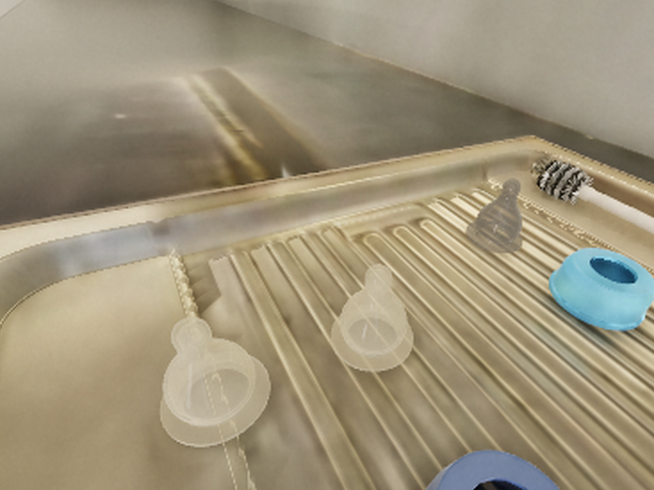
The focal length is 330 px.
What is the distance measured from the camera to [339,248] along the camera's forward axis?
214 millimetres

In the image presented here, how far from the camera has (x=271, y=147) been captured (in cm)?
30.3

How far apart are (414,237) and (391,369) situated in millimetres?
105

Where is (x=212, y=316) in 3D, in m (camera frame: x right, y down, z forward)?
(-0.051, 0.037, 0.172)

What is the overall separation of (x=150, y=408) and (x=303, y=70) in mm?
553

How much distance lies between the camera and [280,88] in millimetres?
471

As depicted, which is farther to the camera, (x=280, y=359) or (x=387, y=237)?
(x=387, y=237)

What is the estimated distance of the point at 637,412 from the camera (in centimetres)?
11.2

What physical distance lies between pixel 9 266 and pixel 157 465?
12.6 cm

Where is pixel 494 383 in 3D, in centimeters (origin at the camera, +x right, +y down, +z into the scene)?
(7.6, 6.2, 13.0)

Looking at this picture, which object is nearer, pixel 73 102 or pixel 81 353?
pixel 81 353

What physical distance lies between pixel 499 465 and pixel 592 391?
77 mm

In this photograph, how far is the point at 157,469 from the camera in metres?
0.112

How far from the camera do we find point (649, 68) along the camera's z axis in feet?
0.964

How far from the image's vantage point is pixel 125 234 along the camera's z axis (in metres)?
0.200

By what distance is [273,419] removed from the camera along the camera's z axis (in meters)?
0.125

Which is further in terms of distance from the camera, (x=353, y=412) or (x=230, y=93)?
(x=230, y=93)
